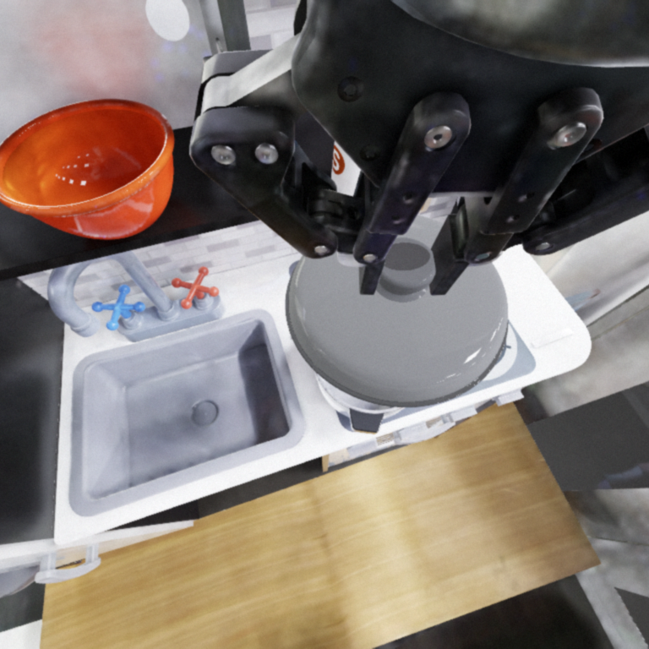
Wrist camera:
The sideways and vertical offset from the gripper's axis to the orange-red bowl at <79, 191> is 22.3cm left and 9.7cm up.
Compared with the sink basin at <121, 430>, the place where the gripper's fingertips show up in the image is higher.
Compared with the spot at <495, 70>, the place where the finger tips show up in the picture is lower.
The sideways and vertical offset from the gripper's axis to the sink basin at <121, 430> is 31.3cm left and 7.5cm down.
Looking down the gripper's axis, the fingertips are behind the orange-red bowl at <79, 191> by 4.9cm.
